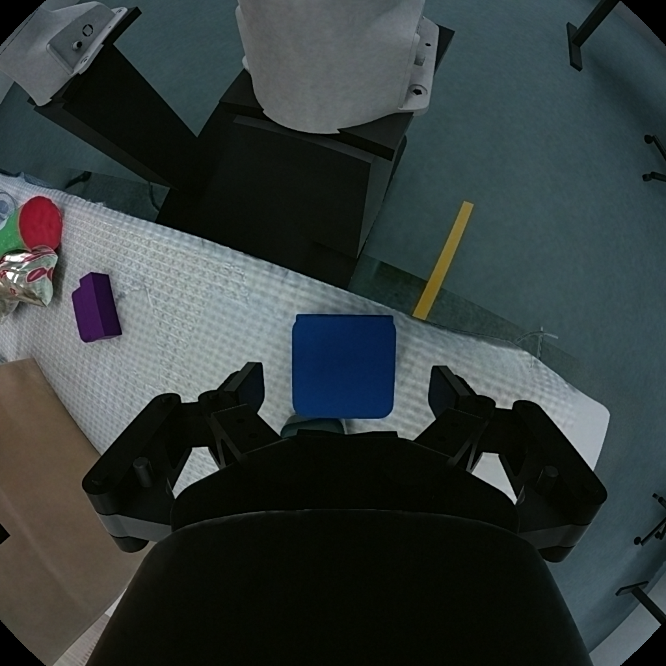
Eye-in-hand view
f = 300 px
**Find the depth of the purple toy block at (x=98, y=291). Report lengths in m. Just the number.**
0.220

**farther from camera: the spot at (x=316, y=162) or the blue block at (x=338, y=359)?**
spot at (x=316, y=162)

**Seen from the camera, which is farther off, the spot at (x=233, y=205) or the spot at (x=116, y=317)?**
spot at (x=233, y=205)

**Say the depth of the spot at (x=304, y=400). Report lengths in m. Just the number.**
0.175

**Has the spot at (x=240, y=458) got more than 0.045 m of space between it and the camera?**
Yep.

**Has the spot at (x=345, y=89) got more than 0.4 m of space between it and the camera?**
Nope.

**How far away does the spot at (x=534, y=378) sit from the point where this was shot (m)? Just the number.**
0.226

